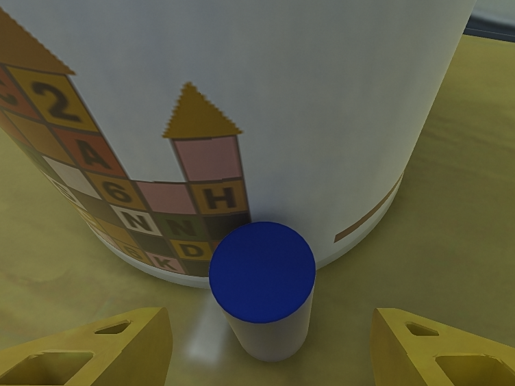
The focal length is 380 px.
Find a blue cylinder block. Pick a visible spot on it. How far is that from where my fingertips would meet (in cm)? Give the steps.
Where the fingertips would meet: pixel (268, 324), depth ≈ 8.9 cm
Blue cylinder block: pixel (242, 282), depth ≈ 9.7 cm
Forward = object depth − fingertip depth = 9.7 − 8.9 = 0.8 cm
Right of the fingertips ≈ -0.7 cm
Down from the fingertips ≈ -0.8 cm
Distance = √(forward² + right² + down²) = √(0.8² + (-0.7)² + (-0.8)²) = 1.3 cm
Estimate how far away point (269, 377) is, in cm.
13.8
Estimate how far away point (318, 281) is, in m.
0.158
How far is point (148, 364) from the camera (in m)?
0.078
